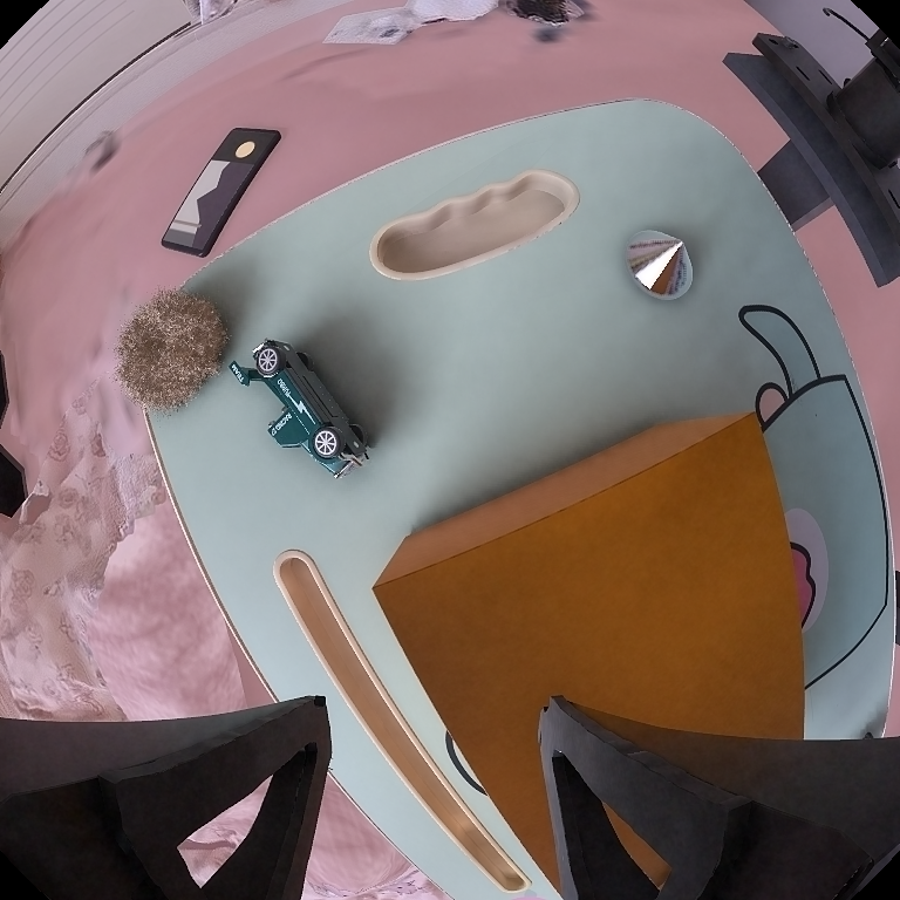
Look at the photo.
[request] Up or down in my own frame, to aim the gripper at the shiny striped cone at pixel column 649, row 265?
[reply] up
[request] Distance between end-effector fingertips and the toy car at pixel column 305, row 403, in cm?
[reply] 12.0
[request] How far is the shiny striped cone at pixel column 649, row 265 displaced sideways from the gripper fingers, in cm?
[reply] 9.5 right
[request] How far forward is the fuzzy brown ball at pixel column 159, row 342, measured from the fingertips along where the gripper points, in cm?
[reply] 8.6
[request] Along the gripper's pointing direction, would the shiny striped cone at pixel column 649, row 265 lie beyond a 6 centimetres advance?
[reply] yes
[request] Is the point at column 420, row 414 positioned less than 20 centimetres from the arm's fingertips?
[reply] yes
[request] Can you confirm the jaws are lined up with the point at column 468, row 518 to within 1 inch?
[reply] no
